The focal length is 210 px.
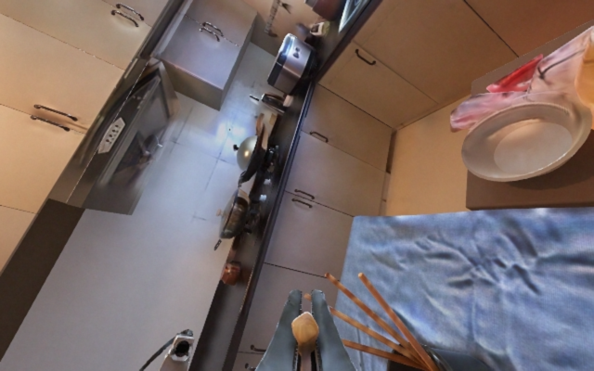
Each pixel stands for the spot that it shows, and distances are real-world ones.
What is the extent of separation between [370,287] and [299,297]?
0.149 meters

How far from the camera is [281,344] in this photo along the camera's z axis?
0.062 metres

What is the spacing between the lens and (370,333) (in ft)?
0.830

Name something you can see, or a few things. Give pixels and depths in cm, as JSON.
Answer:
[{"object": "wooden chopstick", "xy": [385, 326], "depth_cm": 24.0}]

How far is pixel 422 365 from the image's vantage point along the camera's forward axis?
0.797 feet

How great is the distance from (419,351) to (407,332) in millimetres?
25

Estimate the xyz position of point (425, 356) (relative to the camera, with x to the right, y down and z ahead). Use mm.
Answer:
(131, 174, 215)

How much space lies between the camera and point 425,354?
0.707ft

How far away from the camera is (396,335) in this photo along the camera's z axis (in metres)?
0.239

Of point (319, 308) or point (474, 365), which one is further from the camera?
point (474, 365)

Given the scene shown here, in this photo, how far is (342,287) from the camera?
249 mm

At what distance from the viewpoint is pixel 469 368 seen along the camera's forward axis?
0.761 feet

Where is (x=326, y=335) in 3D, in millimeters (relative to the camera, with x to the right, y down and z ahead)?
(9, 46, 66)

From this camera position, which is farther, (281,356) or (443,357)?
(443,357)

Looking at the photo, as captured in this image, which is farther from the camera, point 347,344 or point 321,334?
point 347,344

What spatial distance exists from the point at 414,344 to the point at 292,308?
0.213m

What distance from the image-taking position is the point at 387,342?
249 mm
